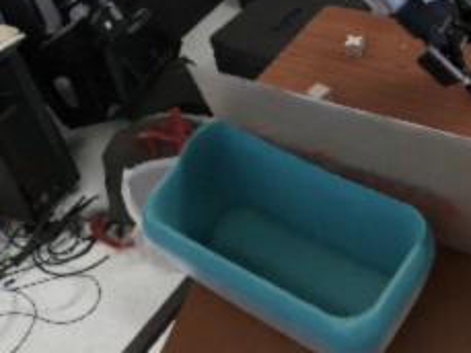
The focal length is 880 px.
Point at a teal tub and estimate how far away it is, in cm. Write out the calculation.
Position in the image: (348, 280)
Endpoints: (244, 311), (327, 172)
Span in the image = sqrt((327 - 244)^2 + (311 - 172)^2) = 162 px
Real span ≈ 22.4 cm
Distance from the camera = focal length * real span / span in the image = 880 * 22.4 / 162 = 121.7 cm
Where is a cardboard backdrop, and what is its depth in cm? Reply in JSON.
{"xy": [424, 169], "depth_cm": 112.3}
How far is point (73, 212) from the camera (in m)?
2.432
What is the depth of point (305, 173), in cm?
126.4
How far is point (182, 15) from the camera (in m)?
2.946
